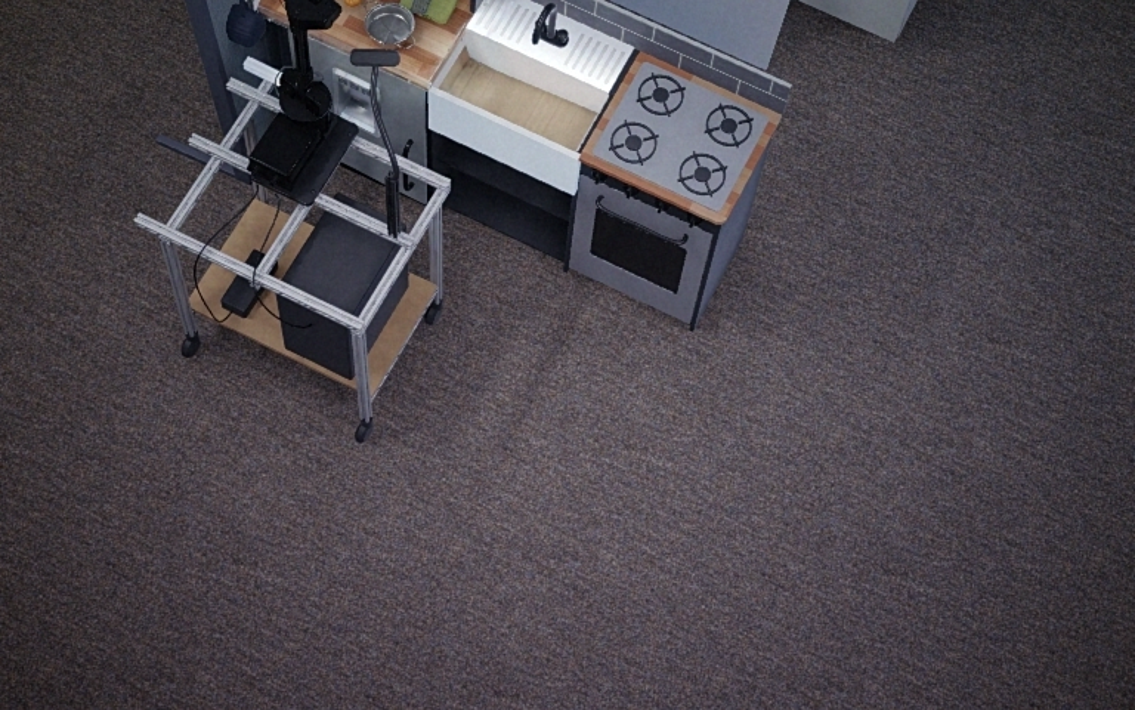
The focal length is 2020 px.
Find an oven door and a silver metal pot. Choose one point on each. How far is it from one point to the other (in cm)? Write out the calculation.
Oven door: at (667, 258), depth ≈ 417.2 cm
Silver metal pot: at (384, 31), depth ≈ 404.8 cm
Difference across the image ≈ 72.6 cm
Depth difference = 417.2 - 404.8 = 12.4 cm
Distance = √(difference across the image² + depth difference²) = √(72.6² + 12.4²) = 73.7 cm
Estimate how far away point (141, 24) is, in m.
4.64
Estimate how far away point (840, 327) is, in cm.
442.1
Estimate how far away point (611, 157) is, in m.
3.95
